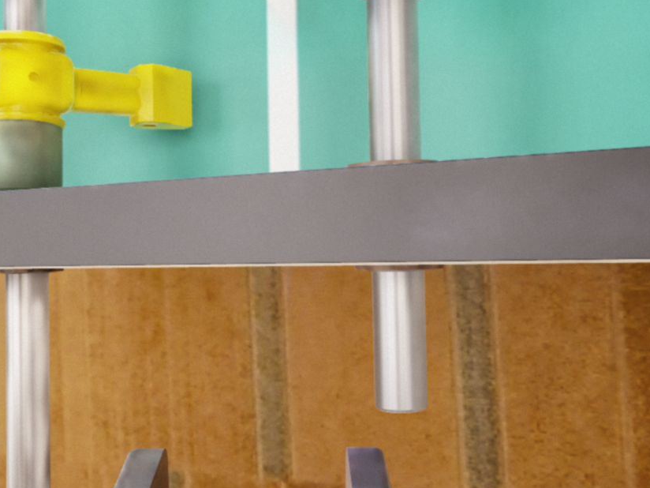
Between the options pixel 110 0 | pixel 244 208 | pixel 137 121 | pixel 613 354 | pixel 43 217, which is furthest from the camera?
pixel 613 354

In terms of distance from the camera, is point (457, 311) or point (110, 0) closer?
point (110, 0)

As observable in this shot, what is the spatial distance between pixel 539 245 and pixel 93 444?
1.26m

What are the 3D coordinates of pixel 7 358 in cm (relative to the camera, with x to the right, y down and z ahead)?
(-11.9, 4.3, 28.2)

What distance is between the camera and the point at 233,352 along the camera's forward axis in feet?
3.92

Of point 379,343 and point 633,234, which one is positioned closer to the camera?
point 633,234

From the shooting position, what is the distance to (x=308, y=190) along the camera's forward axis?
0.20 m

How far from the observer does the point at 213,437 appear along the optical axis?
3.969ft

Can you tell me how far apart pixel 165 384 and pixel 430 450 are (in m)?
0.45

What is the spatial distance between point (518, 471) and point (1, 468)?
0.93 m

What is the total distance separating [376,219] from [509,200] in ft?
0.11

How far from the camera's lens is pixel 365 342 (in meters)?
1.11

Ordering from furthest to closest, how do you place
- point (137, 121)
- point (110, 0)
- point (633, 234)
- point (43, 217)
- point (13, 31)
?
point (110, 0) → point (137, 121) → point (13, 31) → point (43, 217) → point (633, 234)

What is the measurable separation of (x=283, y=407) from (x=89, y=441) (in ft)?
1.27

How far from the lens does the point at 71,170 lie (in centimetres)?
37.6

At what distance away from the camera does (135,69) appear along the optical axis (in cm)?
31.6

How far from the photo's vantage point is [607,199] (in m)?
0.17

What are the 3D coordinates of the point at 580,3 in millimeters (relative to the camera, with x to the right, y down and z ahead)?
(94, -89, 281)

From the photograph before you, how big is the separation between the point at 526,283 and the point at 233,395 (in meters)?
0.49

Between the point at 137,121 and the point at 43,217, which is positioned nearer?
the point at 43,217

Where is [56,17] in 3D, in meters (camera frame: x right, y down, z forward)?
(-0.137, -0.115, 0.380)

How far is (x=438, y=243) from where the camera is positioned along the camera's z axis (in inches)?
7.48

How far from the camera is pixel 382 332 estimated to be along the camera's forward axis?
22.5cm
